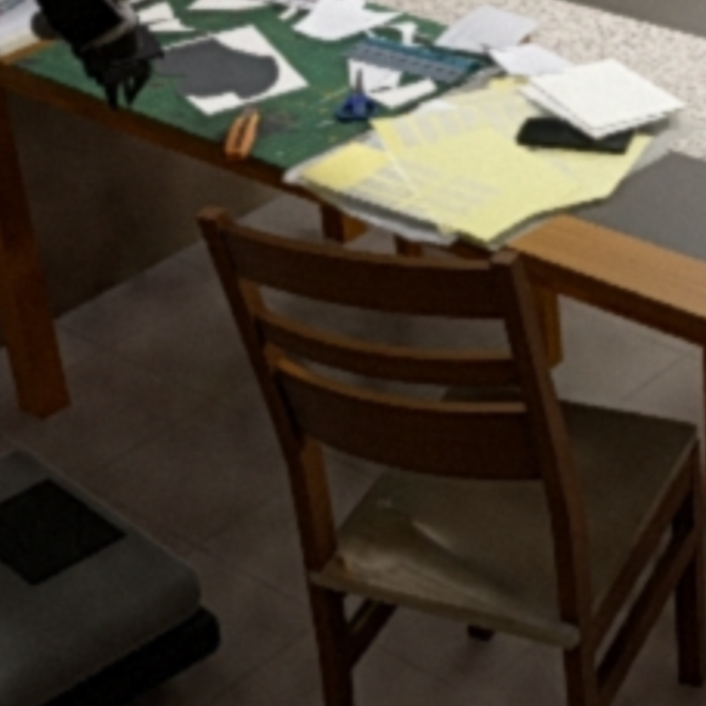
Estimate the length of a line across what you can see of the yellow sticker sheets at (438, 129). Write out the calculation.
Actual size ~ 21.3 cm
Edge pixels: (380, 139), (541, 114)
Size in the image = sqrt((541 - 380)**2 + (139 - 114)**2) = 163 px
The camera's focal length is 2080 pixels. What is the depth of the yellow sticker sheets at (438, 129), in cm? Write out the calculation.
Distance = focal length * actual size / size in the image = 2080 * 21.3 / 163 = 271.8 cm
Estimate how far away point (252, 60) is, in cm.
292.7
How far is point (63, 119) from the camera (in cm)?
367.3
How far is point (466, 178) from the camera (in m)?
2.56
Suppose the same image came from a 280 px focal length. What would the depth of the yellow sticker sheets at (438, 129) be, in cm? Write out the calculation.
Distance = focal length * actual size / size in the image = 280 * 21.3 / 163 = 36.6 cm
